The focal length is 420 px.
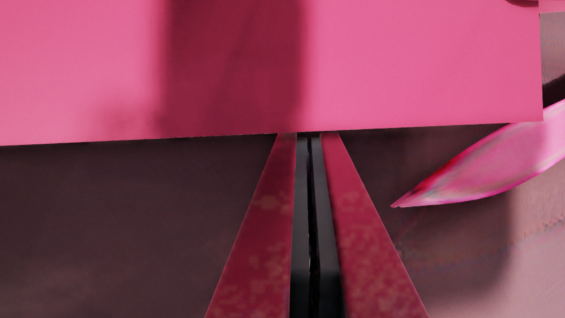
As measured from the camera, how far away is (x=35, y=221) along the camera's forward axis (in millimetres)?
91

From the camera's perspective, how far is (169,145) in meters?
0.102

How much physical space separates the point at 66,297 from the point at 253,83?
63 millimetres

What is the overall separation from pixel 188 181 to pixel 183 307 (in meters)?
0.031

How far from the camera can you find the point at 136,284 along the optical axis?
0.098 meters

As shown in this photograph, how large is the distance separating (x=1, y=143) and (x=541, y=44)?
0.164 m

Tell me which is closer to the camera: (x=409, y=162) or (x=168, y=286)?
(x=168, y=286)

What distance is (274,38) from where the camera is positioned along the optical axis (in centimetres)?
8.3

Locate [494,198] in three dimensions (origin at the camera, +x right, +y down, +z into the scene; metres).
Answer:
(0.070, 0.013, 0.139)

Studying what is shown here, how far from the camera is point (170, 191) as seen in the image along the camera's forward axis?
102mm

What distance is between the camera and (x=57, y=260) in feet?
0.304

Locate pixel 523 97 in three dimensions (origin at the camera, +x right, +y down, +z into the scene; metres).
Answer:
(0.063, -0.016, 0.108)

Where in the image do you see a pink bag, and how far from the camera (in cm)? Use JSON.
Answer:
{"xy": [524, 149], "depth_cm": 12.2}

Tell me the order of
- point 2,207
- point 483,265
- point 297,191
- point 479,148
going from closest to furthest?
point 297,191, point 2,207, point 479,148, point 483,265

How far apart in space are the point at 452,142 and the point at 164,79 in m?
0.095

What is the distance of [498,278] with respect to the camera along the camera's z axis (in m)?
0.139

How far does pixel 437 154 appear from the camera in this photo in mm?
131
